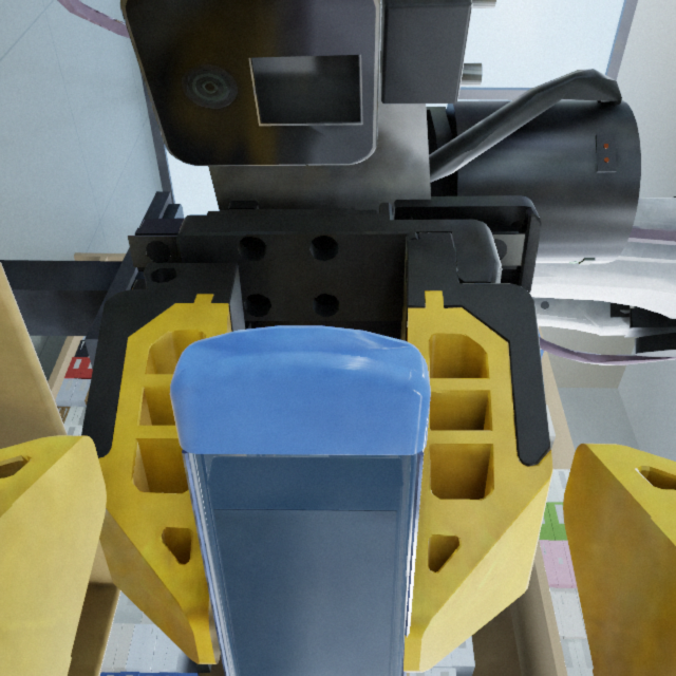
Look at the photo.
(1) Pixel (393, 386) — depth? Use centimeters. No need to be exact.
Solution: Approximately 8 centimeters
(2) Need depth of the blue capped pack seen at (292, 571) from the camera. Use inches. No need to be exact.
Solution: Approximately 4 inches
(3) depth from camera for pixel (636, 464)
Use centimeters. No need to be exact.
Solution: Approximately 9 centimeters
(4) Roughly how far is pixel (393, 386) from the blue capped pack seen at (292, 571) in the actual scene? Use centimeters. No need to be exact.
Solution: Approximately 4 centimeters
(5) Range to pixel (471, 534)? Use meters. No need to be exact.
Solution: Approximately 0.12 meters
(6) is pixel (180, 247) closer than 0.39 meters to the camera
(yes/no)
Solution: Yes
